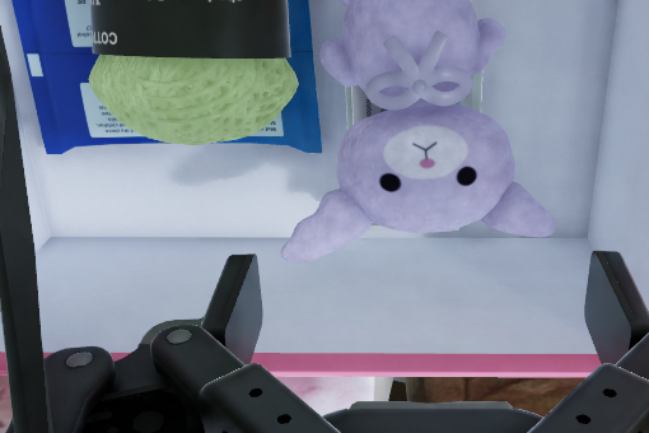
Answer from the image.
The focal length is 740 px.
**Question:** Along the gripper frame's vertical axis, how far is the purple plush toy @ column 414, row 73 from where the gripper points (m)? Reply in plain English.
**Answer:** Around 0.030 m up, I think.

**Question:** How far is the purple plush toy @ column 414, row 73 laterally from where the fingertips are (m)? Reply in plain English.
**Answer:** Around 0.002 m to the left.

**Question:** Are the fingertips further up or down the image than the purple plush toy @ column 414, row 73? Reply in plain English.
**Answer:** The fingertips are further down in the image.

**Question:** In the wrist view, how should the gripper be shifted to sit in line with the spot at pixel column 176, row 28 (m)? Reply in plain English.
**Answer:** The move is 0.085 m to the left and 0.047 m up.

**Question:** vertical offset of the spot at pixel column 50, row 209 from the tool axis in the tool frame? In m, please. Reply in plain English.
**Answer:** The gripper's vertical error to the spot at pixel column 50, row 209, expressed in its own frame, is 0.060 m down.

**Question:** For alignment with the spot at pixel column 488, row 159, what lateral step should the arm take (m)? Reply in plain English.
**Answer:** About 0.026 m to the right, I think.

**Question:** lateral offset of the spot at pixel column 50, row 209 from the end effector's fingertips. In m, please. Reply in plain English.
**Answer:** 0.186 m to the left, approximately.

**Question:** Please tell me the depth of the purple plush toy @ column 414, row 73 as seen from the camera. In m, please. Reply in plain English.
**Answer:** The camera is 0.270 m from the purple plush toy @ column 414, row 73.

